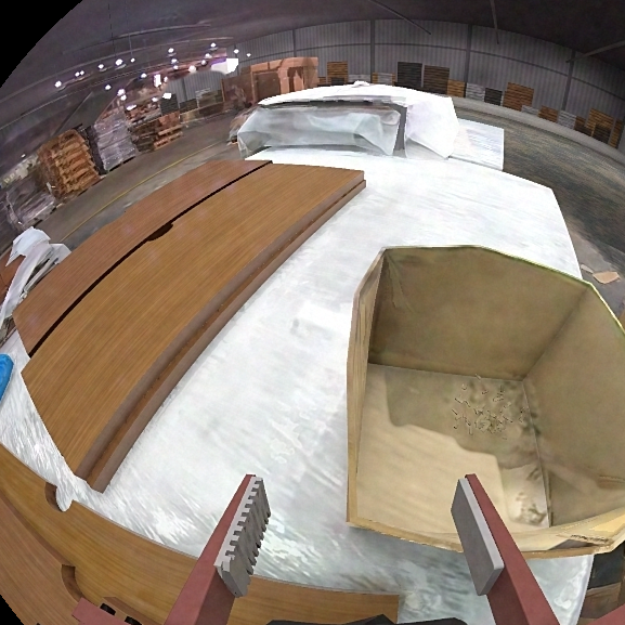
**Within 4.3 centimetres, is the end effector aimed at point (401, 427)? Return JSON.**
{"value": false}

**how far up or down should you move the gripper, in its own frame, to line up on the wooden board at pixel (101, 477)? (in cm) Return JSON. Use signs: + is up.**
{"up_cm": -14.5}

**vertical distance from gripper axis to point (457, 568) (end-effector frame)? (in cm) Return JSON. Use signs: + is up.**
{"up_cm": -19.3}

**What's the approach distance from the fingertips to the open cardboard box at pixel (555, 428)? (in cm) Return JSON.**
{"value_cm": 15.7}

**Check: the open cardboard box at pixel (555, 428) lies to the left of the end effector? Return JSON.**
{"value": false}

